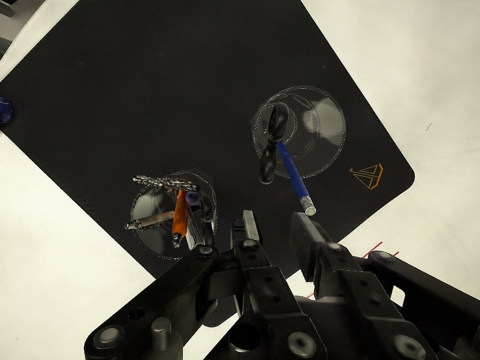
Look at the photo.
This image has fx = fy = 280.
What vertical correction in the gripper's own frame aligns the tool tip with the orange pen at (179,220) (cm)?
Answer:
3.4cm down.
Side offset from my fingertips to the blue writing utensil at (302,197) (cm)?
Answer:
2.8cm right.
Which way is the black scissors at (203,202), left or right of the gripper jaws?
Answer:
Left.
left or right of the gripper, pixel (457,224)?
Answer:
Right.
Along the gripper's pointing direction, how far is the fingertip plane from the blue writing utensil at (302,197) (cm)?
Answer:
3.7cm.
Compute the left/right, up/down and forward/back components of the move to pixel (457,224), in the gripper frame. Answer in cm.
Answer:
30.2cm right, 10.0cm down, 20.6cm forward.
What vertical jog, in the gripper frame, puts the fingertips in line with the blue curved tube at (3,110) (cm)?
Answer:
5.8cm up.
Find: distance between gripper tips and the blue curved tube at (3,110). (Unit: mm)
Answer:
348mm.
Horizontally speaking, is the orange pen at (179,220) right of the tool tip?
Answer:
No.
